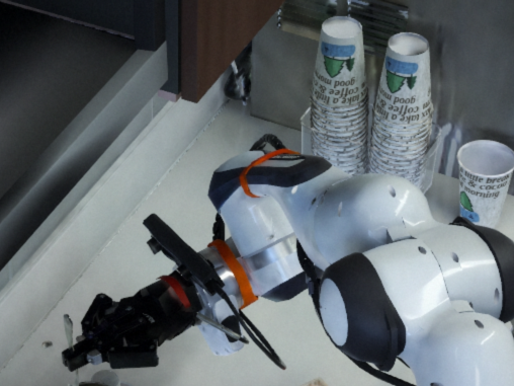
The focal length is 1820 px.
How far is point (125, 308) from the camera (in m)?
2.225
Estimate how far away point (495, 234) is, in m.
1.855
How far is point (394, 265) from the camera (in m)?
1.800
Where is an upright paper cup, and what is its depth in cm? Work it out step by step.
Pixel: (487, 189)
Endpoints: (459, 174), (507, 190)
Span in pixels = sqrt((507 - 459)^2 + (190 - 174)^2) = 51 px
True span: about 7.5 cm
Depth = focal length * true span / span in pixels = 1820 * 7.5 / 51 = 267.6 cm
